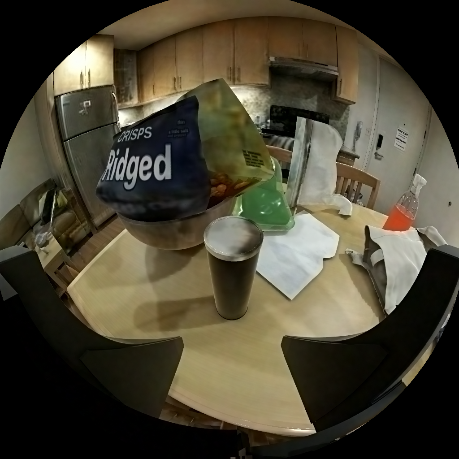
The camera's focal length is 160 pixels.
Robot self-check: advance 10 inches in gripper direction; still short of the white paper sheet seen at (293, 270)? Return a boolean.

false

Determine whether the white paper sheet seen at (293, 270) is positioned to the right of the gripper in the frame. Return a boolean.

true

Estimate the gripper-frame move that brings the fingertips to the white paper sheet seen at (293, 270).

5.1 inches to the right; 1.6 inches down; 8.3 inches forward

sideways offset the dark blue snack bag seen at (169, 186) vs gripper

2.8 inches to the left

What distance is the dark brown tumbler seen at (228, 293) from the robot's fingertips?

roughly 3.1 inches

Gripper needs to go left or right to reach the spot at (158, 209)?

left

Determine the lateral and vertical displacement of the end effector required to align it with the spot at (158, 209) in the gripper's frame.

4.1 inches to the left; 3.5 inches up

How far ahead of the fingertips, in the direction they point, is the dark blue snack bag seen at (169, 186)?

roughly 3.9 inches

